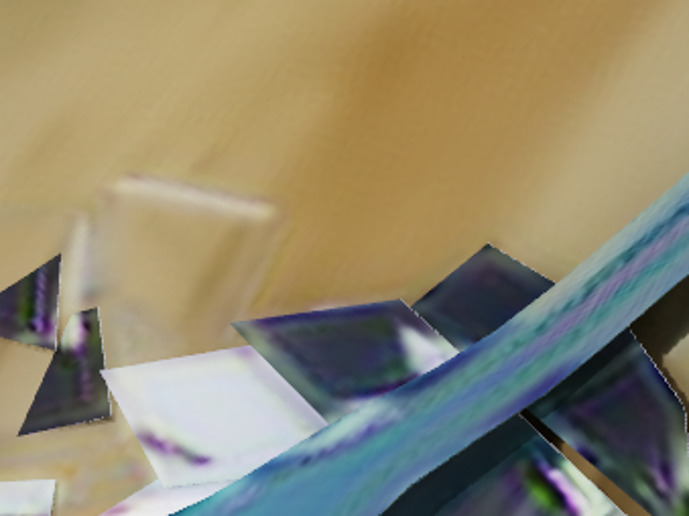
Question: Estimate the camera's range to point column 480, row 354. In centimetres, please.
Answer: 32.7

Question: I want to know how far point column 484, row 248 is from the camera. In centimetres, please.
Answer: 35.4

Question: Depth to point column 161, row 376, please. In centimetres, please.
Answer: 34.3

